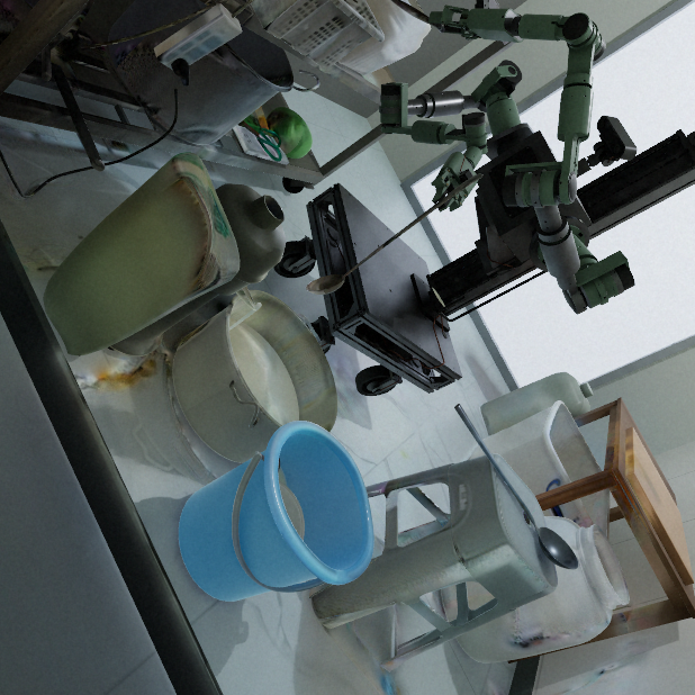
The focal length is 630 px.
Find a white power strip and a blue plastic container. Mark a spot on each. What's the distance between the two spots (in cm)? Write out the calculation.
White power strip: pixel (199, 41), depth ~ 129.3 cm
Blue plastic container: pixel (222, 559), depth ~ 123.2 cm
Offset across the image ~ 105.3 cm
Depth offset = 129.3 - 123.2 = 6.1 cm
Straight-line distance = sqrt(offset across the image**2 + depth offset**2) = sqrt(105.3**2 + 6.1**2) = 105.5 cm
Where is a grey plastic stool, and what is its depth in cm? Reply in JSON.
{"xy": [511, 553], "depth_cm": 140.6}
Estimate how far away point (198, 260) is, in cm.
112.3
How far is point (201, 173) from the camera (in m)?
1.153
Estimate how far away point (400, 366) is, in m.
2.006
